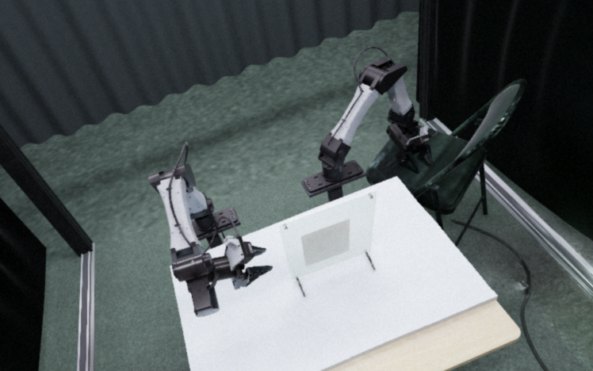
Prompt: Work out which of the spot at column 395, row 299 and the spot at column 124, row 330 is closer to the camera.
Response: The spot at column 395, row 299 is closer to the camera.

Prompt: Depth-wise, which is further back, the spot at column 555, row 281 or the spot at column 588, row 46?
Response: The spot at column 555, row 281 is farther.

Prompt: Find the distance between the spot at column 530, row 19 and the camera. Measure in cm.
Response: Approximately 170cm.

